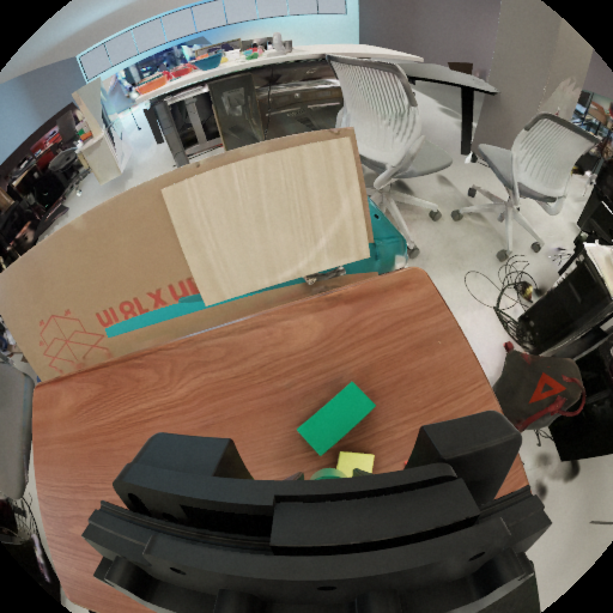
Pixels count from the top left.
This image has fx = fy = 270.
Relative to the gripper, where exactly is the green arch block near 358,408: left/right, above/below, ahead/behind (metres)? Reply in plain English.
0.028 m to the right, 0.003 m up and 0.066 m forward, gripper frame.

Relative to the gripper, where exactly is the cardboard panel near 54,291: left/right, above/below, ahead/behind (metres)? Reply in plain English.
0.364 m to the left, 0.089 m up and 0.135 m forward, gripper frame.

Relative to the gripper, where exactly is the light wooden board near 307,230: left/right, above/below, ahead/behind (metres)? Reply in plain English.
0.015 m to the left, 0.143 m up and 0.204 m forward, gripper frame.

